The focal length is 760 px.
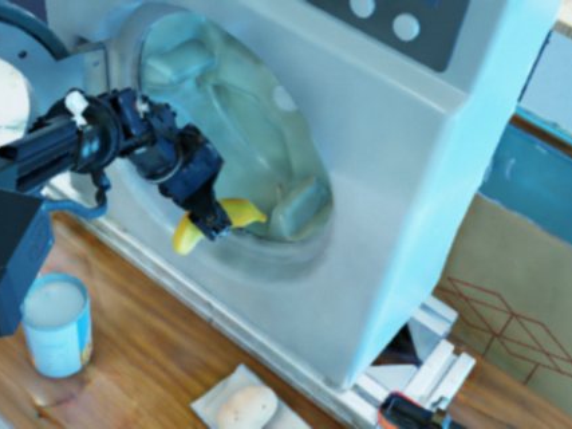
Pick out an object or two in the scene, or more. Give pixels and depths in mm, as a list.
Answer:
- light brown potato (255, 413): 690 mm
- blue soup can (55, 321): 682 mm

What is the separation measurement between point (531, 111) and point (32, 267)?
0.616m

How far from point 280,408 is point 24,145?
44.2cm

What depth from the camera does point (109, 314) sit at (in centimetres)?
78.3

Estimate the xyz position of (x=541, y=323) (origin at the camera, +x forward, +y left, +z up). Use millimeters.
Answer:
(772, -262, -112)

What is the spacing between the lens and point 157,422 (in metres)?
0.710

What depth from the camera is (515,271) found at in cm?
75.6

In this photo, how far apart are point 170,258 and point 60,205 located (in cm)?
34.9

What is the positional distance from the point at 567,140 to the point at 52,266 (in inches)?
21.88

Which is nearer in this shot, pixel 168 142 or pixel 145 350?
pixel 168 142

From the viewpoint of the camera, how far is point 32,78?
635 mm

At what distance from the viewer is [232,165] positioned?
790 millimetres

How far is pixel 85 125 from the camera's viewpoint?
0.438 m

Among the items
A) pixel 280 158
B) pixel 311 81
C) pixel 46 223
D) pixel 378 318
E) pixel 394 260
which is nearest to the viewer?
pixel 46 223

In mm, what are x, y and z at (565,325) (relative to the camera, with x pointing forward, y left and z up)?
(753, -279, -110)

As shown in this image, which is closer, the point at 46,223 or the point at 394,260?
the point at 46,223

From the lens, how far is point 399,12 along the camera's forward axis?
0.452m

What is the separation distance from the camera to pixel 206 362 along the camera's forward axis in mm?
758
